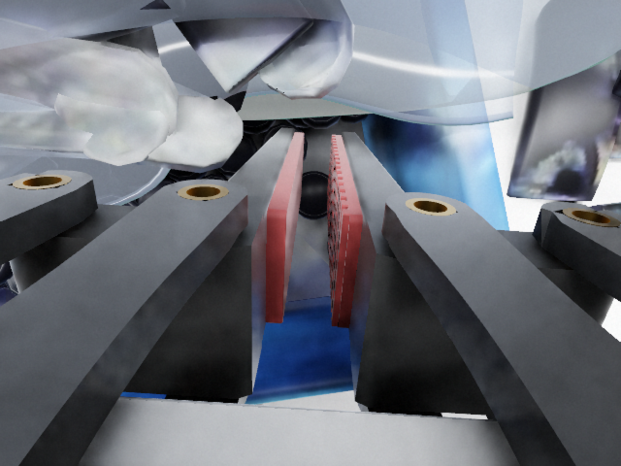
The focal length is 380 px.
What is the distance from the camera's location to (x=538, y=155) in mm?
133

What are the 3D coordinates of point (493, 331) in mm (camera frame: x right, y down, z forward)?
(12, 6, 25)

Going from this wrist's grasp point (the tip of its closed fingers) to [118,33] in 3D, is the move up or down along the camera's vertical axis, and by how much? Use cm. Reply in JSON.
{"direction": "up", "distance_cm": 2.1}

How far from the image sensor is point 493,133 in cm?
14.3

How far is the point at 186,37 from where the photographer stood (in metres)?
0.09

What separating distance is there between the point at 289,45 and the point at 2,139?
2.63 inches

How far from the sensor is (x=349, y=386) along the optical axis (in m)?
0.10

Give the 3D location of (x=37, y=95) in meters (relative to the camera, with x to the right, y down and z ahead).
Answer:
(-0.060, -0.030, 0.085)

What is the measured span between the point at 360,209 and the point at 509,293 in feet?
0.11

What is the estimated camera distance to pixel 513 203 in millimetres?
140

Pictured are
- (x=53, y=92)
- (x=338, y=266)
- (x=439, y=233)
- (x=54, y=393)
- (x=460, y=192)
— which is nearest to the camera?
(x=54, y=393)

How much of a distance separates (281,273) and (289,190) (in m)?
0.01

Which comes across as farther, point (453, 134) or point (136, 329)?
point (453, 134)

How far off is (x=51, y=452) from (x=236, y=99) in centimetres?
9.9

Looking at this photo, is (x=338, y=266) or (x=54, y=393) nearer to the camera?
(x=54, y=393)

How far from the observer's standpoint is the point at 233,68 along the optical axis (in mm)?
86

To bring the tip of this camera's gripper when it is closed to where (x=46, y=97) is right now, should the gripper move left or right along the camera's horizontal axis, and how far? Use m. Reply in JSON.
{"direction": "left", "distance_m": 0.060}

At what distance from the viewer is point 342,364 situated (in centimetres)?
10.0

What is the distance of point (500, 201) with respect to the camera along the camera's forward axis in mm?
102

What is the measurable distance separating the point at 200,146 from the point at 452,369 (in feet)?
0.25

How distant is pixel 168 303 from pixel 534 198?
0.464 ft

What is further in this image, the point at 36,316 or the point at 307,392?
the point at 307,392

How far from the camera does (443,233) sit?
39 millimetres

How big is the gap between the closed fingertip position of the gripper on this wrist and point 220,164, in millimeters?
33

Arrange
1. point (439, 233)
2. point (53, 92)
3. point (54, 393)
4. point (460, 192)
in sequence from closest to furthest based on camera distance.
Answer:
point (54, 393)
point (439, 233)
point (53, 92)
point (460, 192)

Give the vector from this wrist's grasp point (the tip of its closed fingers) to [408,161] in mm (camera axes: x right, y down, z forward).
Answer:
(31, -3, 5)

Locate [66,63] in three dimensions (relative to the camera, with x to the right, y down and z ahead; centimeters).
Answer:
(-5.1, -3.5, 8.0)
